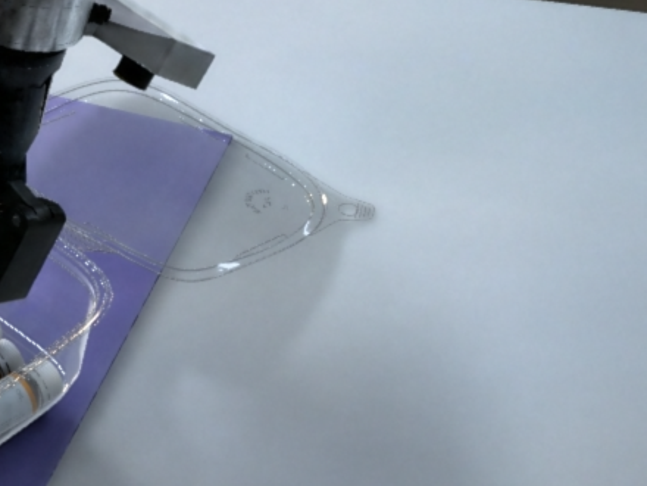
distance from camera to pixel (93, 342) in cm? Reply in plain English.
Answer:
The distance from the camera to pixel (93, 342) is 226 centimetres.
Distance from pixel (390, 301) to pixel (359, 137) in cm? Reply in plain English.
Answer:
The real-world distance between pixel (359, 137) and pixel (390, 301) is approximately 13 centimetres.
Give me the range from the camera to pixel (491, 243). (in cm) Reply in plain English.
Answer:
Pixel (491, 243) lies at roughly 231 centimetres from the camera.
